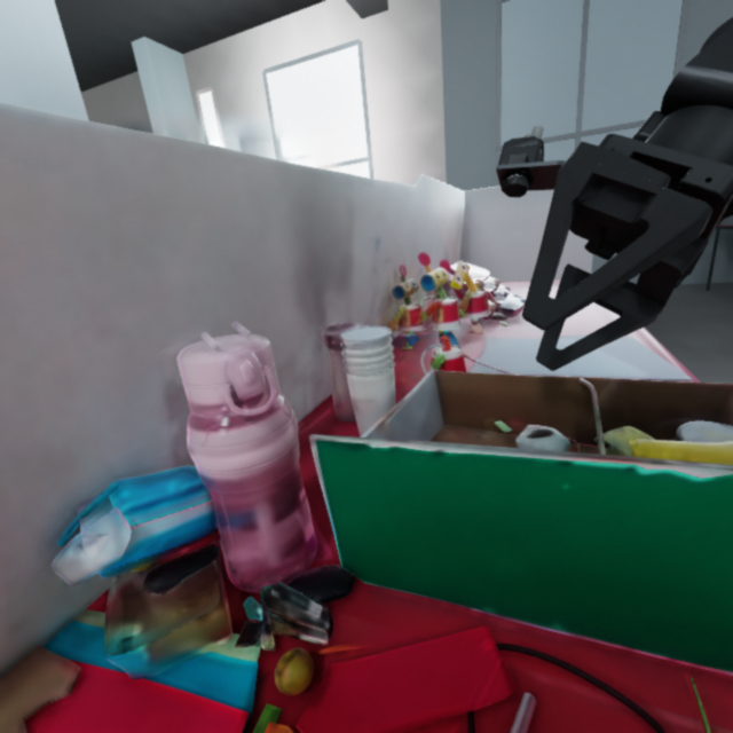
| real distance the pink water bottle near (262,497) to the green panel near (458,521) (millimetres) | 162 |
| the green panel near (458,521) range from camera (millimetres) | 296 |
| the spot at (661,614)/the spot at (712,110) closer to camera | spot at (712,110) |
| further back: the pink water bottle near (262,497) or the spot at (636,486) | pink water bottle near (262,497) |
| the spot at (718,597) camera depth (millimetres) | 242 |
